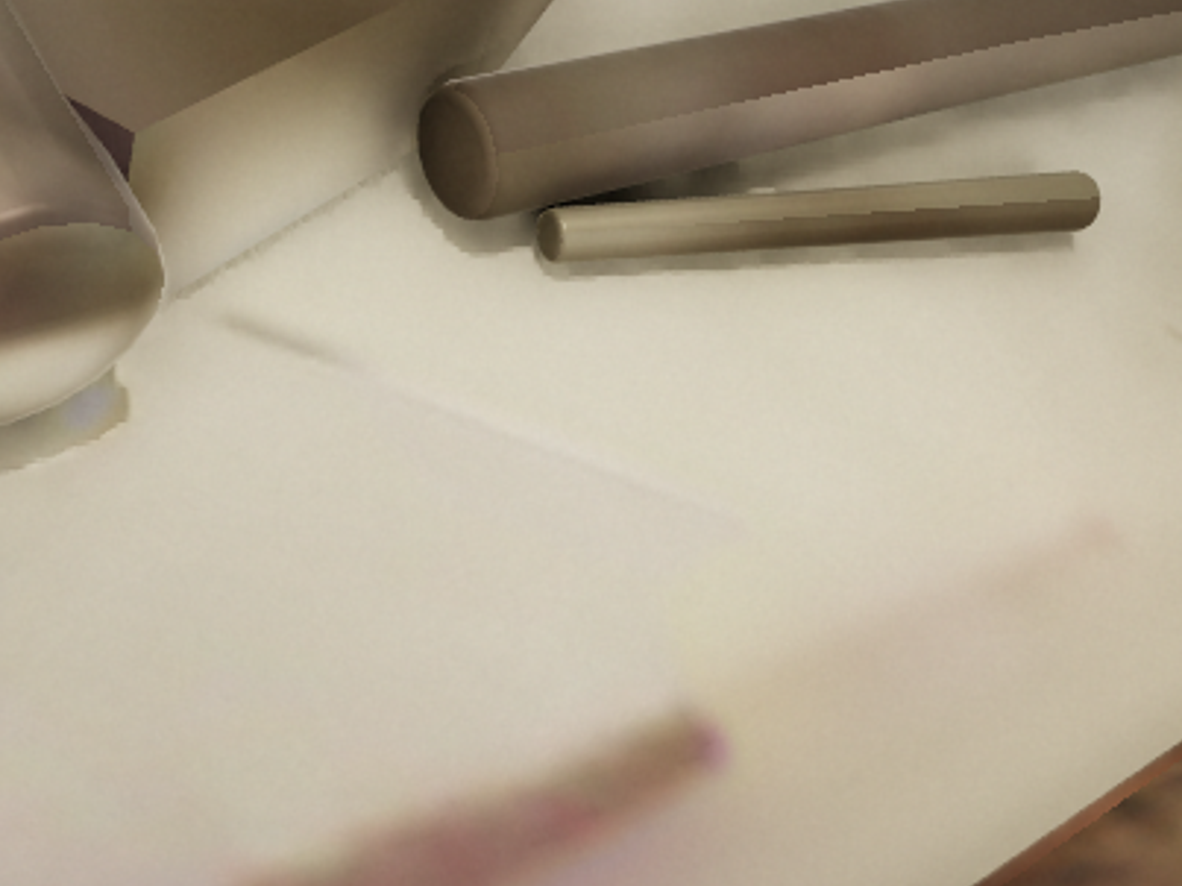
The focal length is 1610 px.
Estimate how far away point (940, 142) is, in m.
0.285
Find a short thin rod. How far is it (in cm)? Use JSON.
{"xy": [819, 206], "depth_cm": 24.2}
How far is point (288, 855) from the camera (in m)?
0.155
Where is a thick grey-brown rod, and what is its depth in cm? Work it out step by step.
Location: (743, 74)
Edge pixels: (821, 11), (844, 134)
Size in the image = √((844 - 821)² + (134 - 11)²) = 125 px
Real size ≈ 2.0 cm
Distance from the camera = focal length · real size / size in the image = 1610 · 2.0 / 125 = 25.8 cm
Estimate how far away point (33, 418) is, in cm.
17.5
